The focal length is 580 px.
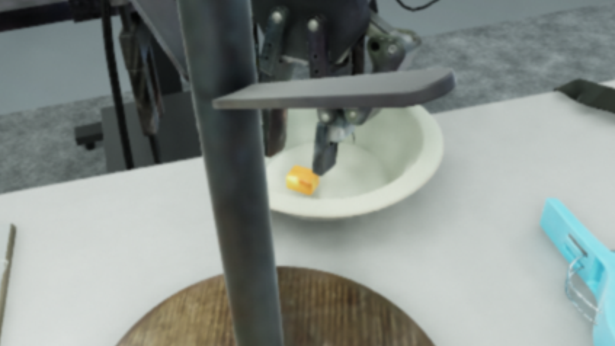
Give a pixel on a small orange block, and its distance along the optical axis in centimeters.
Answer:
(304, 183), 39.6 centimeters

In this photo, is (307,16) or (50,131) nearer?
(307,16)

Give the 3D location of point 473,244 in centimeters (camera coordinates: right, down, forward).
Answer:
(10.0, 4.4, 36.6)

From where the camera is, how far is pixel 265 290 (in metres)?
0.21

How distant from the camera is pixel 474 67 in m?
2.13

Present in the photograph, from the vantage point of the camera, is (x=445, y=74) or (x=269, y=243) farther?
(x=269, y=243)

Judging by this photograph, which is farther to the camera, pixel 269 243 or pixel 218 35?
pixel 269 243

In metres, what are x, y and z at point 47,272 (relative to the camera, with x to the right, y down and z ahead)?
(-0.162, 0.062, 0.354)

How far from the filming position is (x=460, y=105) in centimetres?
192.5

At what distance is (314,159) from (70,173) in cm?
148.6

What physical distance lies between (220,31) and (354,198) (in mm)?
213

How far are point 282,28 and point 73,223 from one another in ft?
0.64

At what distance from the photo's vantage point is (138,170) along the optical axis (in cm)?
43.7

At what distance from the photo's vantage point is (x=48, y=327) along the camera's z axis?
32.1 centimetres

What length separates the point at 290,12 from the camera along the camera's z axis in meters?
0.35

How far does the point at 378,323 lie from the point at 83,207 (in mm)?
227

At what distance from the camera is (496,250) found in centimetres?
36.2

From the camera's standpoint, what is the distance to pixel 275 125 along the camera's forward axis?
39.6cm
